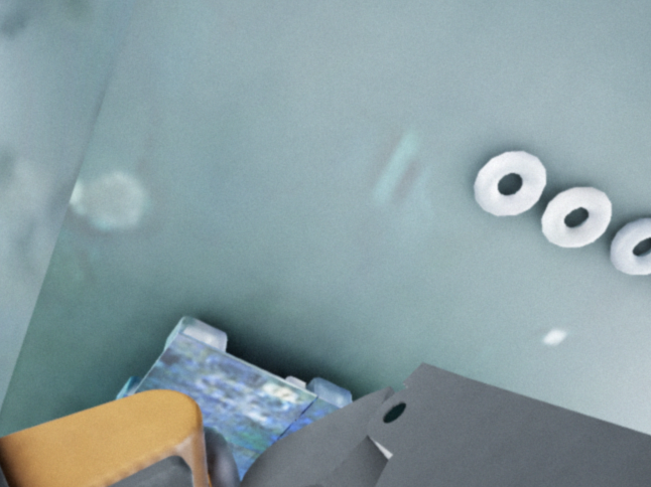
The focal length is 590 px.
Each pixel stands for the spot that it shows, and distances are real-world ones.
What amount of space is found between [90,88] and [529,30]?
91 millimetres

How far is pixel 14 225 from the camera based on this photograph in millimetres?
138

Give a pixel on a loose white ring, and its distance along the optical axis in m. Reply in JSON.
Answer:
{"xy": [513, 202], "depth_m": 0.135}

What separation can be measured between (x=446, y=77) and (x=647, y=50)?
1.65 inches

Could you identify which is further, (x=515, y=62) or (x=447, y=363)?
(x=447, y=363)

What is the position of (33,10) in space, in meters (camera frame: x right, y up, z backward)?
(-0.056, 0.045, -0.113)

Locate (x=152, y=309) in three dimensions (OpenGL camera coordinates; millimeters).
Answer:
(-45, -17, -153)

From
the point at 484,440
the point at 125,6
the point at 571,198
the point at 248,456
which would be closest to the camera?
the point at 484,440

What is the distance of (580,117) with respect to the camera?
129 millimetres

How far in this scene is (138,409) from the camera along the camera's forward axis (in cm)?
9.4

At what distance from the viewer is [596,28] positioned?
0.390ft

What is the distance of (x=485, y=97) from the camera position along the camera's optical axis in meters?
0.13

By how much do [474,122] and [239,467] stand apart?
0.12 m

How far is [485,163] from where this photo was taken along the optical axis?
0.13 m

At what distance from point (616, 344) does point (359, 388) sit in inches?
2.92

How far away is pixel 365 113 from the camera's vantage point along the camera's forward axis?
0.13 metres

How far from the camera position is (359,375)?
169 mm

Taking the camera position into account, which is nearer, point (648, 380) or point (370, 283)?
point (370, 283)
